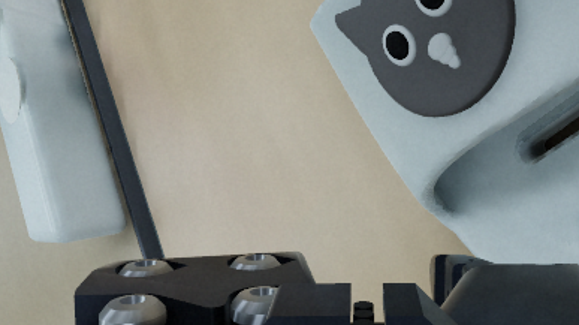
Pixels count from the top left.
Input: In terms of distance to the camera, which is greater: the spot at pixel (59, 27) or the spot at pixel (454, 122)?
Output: spot at pixel (59, 27)
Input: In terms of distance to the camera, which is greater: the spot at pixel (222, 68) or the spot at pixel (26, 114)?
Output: spot at pixel (26, 114)
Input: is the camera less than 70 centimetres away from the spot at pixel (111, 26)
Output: Yep
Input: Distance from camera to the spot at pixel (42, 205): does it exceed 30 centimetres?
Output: Yep
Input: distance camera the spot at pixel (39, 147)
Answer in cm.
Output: 40.2
